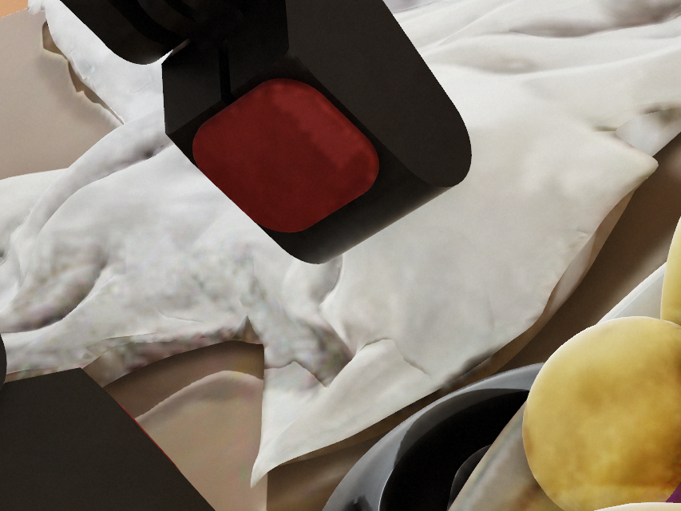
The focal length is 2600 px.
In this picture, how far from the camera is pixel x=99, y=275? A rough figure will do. approximately 61 centimetres
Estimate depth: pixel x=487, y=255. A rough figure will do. approximately 54 centimetres
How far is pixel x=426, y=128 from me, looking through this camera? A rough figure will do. approximately 51 centimetres
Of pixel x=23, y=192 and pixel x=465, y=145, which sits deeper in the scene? pixel x=23, y=192
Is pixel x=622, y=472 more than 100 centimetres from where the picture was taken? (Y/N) N
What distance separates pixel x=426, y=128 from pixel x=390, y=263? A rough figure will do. approximately 4 centimetres
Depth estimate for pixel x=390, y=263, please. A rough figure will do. approximately 54 centimetres
